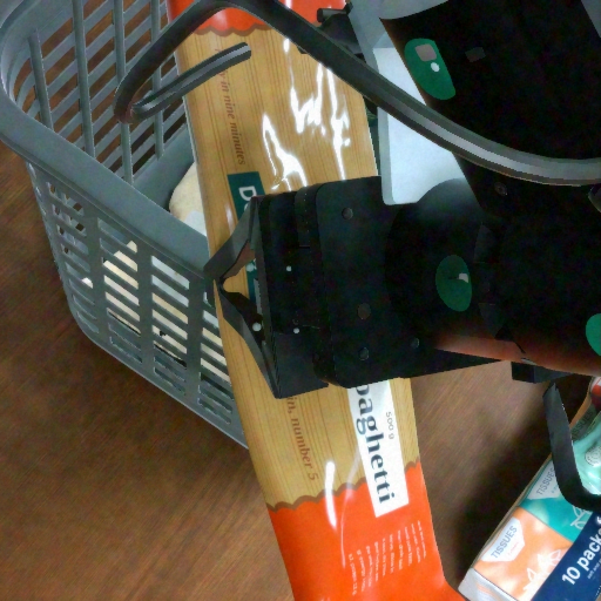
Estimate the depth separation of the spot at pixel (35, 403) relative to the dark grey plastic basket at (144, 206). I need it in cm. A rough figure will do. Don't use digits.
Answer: twenty-four centimetres
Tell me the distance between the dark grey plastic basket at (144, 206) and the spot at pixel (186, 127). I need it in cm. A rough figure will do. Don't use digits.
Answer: thirty-three centimetres
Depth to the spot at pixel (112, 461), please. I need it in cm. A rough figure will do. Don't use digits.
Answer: eighty-two centimetres
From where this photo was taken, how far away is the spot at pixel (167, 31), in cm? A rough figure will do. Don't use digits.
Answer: thirty-two centimetres
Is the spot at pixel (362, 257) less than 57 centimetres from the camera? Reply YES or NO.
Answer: YES
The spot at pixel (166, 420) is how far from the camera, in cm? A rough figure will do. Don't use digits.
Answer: eighty-four centimetres
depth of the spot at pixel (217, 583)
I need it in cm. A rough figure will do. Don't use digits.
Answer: seventy-nine centimetres
